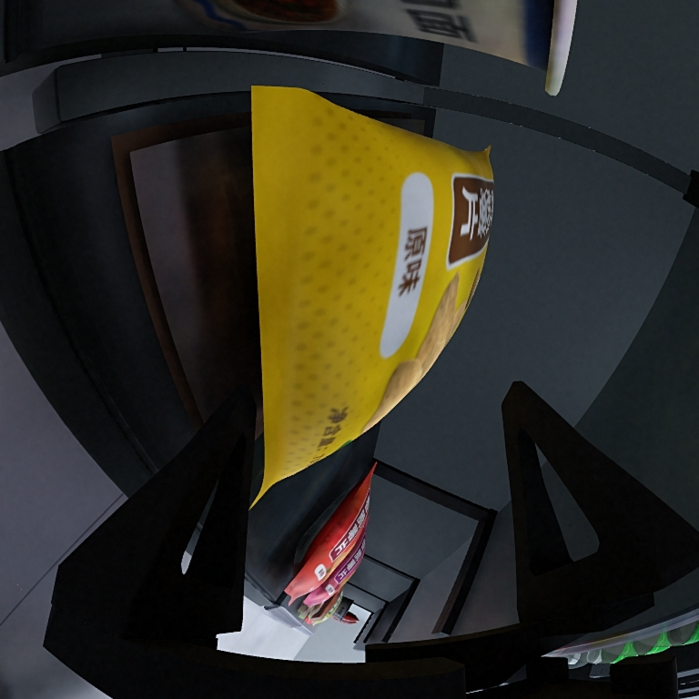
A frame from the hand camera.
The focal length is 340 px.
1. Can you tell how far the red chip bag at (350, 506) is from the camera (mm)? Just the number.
461
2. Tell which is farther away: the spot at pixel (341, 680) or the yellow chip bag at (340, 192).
yellow chip bag at (340, 192)
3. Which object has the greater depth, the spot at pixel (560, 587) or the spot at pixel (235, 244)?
spot at pixel (235, 244)
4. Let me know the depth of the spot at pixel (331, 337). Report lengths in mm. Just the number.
104
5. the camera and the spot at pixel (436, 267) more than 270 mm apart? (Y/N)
N
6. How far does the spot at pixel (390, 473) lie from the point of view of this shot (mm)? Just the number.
741
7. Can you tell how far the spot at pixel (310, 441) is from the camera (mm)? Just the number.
132
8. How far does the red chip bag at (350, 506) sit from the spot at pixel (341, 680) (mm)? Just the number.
467
